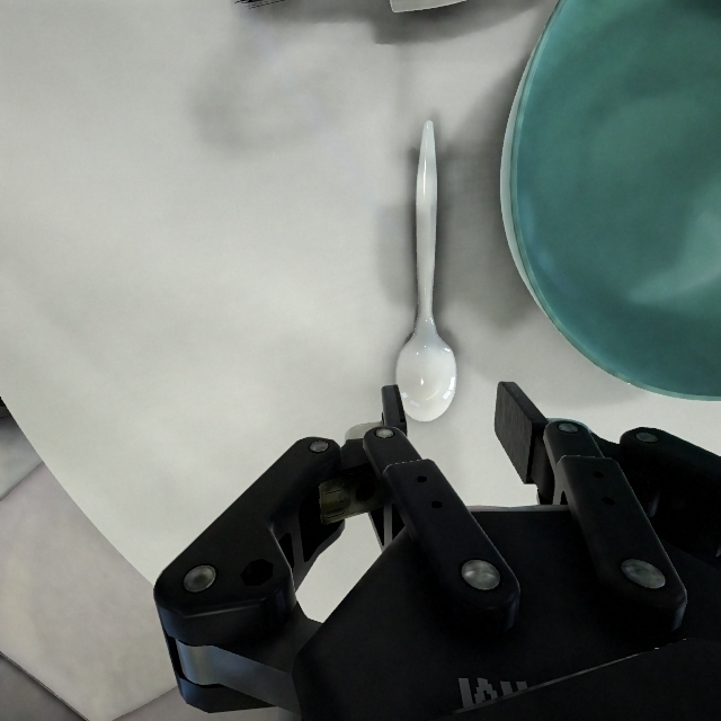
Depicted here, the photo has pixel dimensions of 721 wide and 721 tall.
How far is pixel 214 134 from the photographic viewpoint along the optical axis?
7.89 inches

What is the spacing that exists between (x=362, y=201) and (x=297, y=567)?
0.536 feet

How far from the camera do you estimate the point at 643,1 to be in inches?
6.80

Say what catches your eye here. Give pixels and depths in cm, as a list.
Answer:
- white plastic spoon (428, 393): 22.0 cm

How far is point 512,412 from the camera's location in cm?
15.0

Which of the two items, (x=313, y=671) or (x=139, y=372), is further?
(x=139, y=372)

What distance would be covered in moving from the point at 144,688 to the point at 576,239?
880 mm

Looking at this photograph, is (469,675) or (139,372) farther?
(139,372)

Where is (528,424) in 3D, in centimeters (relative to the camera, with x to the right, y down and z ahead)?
(5.1, 1.9, 13.4)

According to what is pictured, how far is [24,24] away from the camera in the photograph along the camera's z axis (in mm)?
188

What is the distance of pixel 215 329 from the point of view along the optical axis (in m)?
0.228

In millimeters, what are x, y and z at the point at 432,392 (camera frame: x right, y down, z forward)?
(36, 16, 220)

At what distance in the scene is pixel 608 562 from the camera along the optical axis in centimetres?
7.2

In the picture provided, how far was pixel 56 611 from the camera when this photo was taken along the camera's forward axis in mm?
657

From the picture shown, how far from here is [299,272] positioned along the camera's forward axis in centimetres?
21.9

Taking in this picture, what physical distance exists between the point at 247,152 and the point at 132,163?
54 millimetres

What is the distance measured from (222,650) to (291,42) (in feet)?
0.718

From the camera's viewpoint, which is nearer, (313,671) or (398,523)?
(313,671)
